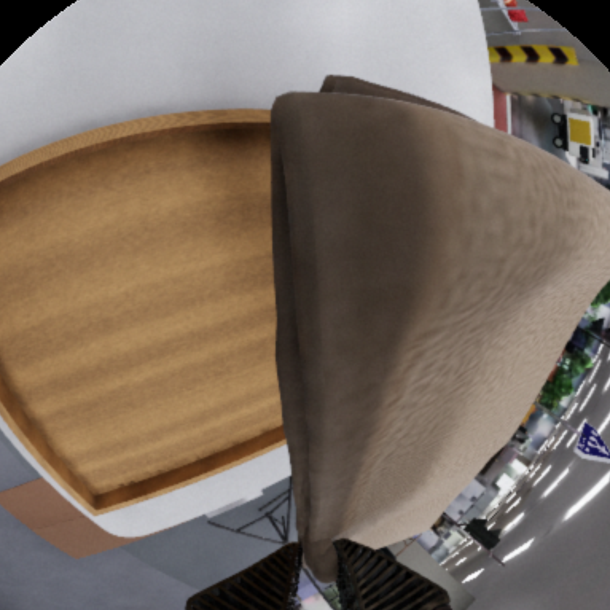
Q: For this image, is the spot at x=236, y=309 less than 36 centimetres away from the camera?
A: Yes
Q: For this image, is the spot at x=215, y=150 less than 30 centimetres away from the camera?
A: Yes
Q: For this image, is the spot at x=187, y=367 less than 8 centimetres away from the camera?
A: No
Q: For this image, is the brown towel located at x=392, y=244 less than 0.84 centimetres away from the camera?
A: No
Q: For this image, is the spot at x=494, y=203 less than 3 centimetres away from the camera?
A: Yes
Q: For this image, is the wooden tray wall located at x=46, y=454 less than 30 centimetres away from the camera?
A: Yes
